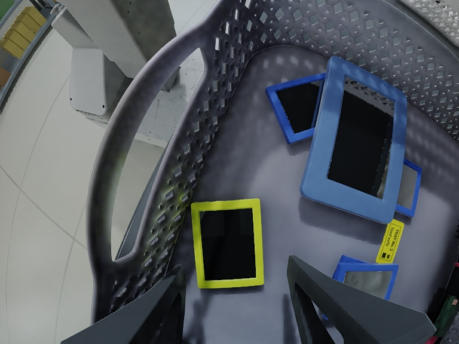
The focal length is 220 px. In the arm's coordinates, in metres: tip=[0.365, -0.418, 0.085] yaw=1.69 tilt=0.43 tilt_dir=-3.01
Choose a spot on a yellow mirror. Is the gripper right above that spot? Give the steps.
Yellow mirror: at (219, 238)
Where the gripper would land: (235, 261)
Gap right in the image ~ -0.008 m
Gap up in the image ~ 0.015 m
Image right, in the arm's axes = (cos(yaw), sin(yaw)) = (cos(1.69), sin(1.69)) = (-0.119, 0.993)
Image up, in the arm's axes = (-sin(yaw), cos(yaw)) = (-0.993, -0.119)
Move = gap right * image right + gap up * image up = -0.008 * (-0.119, 0.993) + 0.015 * (-0.993, -0.119) = (-0.014, -0.010) m
Goal = tip + move = (0.365, -0.418) + (-0.014, -0.010) = (0.351, -0.428) m
Length of the move = sqrt((-0.014)**2 + (-0.010)**2) = 0.017 m
Lined up (within 0.02 m)? 0.017 < 0.02, so yes
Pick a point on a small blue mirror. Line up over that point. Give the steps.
Small blue mirror: at (300, 116)
Where the gripper would land: (235, 261)
Gap right in the image ~ 0.048 m
Gap up in the image ~ 0.087 m
Image right, in the arm's axes = (cos(yaw), sin(yaw)) = (cos(1.69), sin(1.69)) = (-0.119, 0.993)
Image up, in the arm's axes = (-sin(yaw), cos(yaw)) = (-0.993, -0.119)
Move = gap right * image right + gap up * image up = 0.048 * (-0.119, 0.993) + 0.087 * (-0.993, -0.119) = (-0.092, 0.037) m
Goal = tip + move = (0.365, -0.418) + (-0.092, 0.037) = (0.273, -0.381) m
Length of the move = sqrt((-0.092)**2 + 0.037**2) = 0.099 m
Lined up already (within 0.02 m)? 0.099 >= 0.02, so no
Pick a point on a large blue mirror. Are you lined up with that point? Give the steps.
Large blue mirror: at (365, 110)
Where the gripper would land: (235, 261)
Gap right in the image ~ 0.096 m
Gap up in the image ~ 0.091 m
Image right, in the arm's axes = (cos(yaw), sin(yaw)) = (cos(1.69), sin(1.69)) = (-0.119, 0.993)
Image up, in the arm's axes = (-sin(yaw), cos(yaw)) = (-0.993, -0.119)
Move = gap right * image right + gap up * image up = 0.096 * (-0.119, 0.993) + 0.091 * (-0.993, -0.119) = (-0.102, 0.084) m
Goal = tip + move = (0.365, -0.418) + (-0.102, 0.084) = (0.263, -0.334) m
Length of the move = sqrt((-0.102)**2 + 0.084**2) = 0.132 m
Lined up (within 0.02 m)? 0.132 >= 0.02, so no
